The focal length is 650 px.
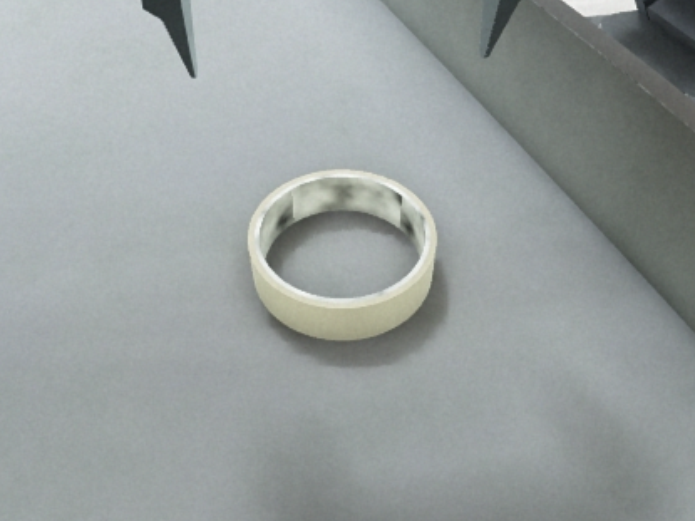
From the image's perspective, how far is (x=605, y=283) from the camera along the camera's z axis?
0.297 meters

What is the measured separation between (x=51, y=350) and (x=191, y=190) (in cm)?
11.5

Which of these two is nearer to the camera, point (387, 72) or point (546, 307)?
point (546, 307)

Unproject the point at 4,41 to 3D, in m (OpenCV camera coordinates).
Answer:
(-0.285, -0.162, 0.454)

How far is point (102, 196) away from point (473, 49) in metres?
0.238

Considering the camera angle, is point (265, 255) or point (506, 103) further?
point (506, 103)

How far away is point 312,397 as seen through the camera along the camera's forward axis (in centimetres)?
26.0

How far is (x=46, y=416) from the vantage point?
9.88 inches

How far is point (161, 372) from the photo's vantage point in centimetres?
26.7

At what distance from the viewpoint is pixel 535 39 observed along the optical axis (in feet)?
1.053

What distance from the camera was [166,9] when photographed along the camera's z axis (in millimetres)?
185

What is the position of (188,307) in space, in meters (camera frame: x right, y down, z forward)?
(-0.073, 0.022, 0.290)

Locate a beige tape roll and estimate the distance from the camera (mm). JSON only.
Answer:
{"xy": [364, 319], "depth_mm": 268}

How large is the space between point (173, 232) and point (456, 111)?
188 mm

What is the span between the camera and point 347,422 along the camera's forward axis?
0.827 ft

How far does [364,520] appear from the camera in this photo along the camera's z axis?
22.5cm

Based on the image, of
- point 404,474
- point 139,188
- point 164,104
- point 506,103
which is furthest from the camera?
point 164,104

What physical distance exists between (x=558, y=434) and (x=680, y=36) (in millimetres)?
712
